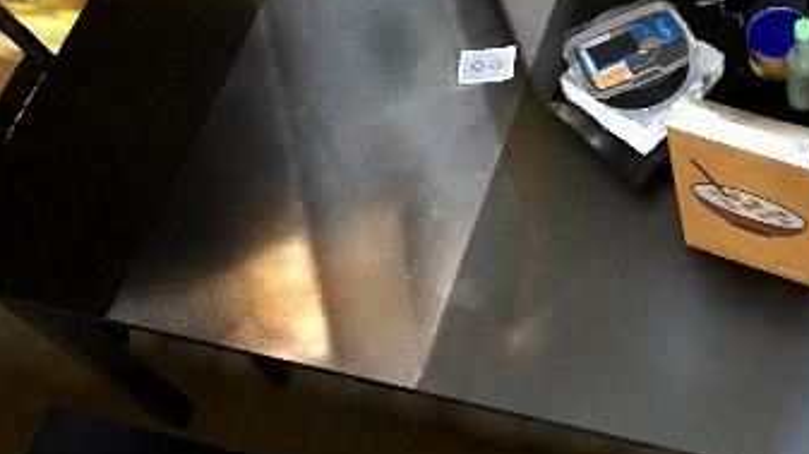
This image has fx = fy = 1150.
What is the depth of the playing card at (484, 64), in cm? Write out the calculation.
True size ≈ 8.4 cm
Endpoints: (461, 67), (513, 62)
Size in pixels = √((513 − 461)² + (67 − 62)²) = 52 px
Distance = focal length × true size / size in pixels = 1150 × 8.4 / 52 = 185.8 cm
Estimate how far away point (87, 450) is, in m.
2.00
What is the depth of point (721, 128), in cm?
131.2
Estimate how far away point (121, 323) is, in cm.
174.9
